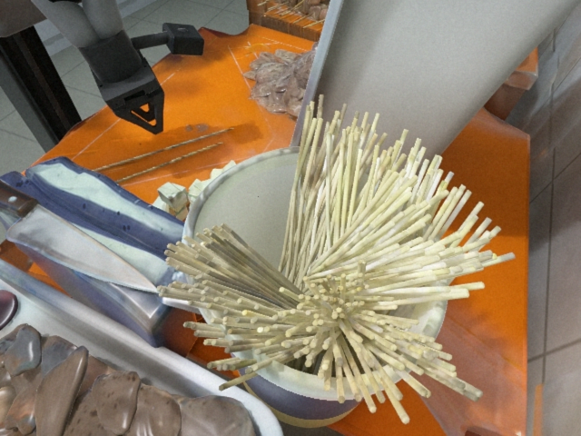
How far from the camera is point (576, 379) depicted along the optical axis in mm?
340

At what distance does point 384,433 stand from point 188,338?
0.22 m

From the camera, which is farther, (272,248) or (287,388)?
(272,248)

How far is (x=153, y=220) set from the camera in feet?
1.09

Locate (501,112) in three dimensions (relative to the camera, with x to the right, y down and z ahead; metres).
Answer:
(0.518, -0.260, 0.849)

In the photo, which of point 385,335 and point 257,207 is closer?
point 385,335

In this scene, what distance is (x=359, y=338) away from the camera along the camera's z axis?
0.606 ft

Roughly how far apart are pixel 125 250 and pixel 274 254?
0.16m

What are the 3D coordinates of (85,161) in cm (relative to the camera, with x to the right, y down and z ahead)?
(-31.1, -8.6, 52.6)

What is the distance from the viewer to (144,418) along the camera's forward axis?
0.26 metres

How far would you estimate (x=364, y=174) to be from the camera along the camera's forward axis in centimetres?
31.1

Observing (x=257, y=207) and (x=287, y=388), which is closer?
(x=287, y=388)

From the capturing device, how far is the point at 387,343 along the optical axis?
183 mm

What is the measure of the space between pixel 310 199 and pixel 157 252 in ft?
0.48

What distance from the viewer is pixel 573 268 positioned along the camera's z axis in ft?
1.38

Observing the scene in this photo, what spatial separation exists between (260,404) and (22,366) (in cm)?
21.9

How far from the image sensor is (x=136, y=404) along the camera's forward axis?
0.864ft
